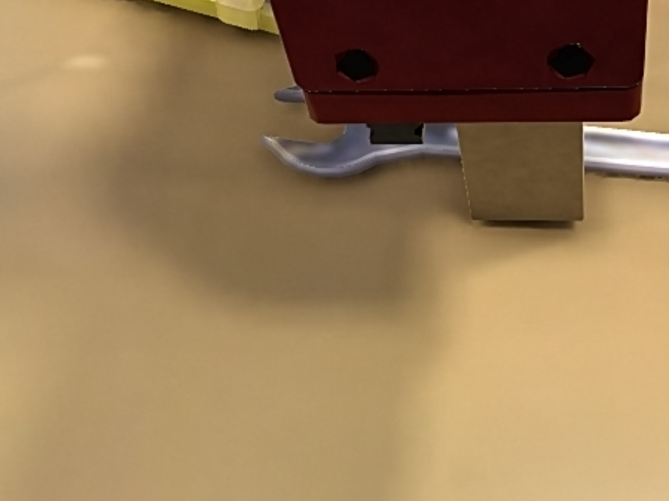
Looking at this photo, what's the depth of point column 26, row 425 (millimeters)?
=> 212 mm.
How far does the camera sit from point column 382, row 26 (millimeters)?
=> 122 mm.
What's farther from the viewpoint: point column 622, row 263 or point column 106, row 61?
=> Point column 106, row 61.
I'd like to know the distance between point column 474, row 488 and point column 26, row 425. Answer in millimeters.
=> 88 mm.
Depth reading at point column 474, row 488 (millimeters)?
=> 197 mm.
